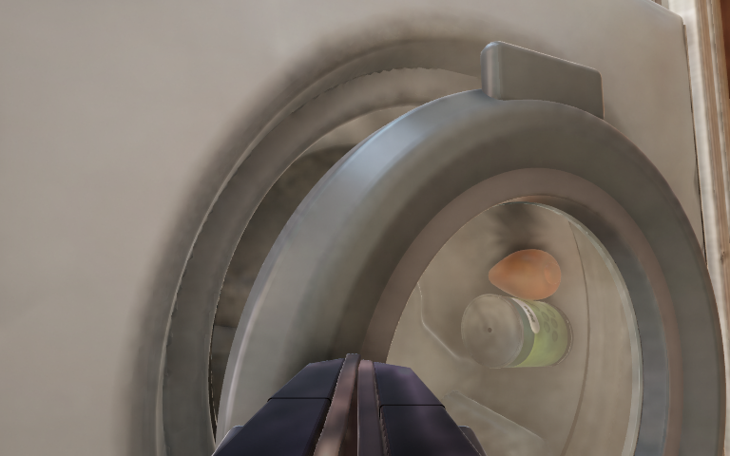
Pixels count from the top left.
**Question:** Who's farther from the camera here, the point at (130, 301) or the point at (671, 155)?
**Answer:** The point at (671, 155)

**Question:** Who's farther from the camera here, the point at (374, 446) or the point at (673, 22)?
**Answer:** The point at (673, 22)

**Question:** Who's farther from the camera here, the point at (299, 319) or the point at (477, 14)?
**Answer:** The point at (477, 14)

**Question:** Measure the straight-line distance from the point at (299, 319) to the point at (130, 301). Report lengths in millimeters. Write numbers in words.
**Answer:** Thirty-nine millimetres

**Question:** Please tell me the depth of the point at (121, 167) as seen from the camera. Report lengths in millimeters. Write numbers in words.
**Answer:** Eighty-nine millimetres

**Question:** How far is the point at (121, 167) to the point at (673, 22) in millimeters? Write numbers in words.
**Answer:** Three hundred eight millimetres

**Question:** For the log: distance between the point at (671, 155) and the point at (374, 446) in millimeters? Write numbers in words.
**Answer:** Two hundred fifty-eight millimetres

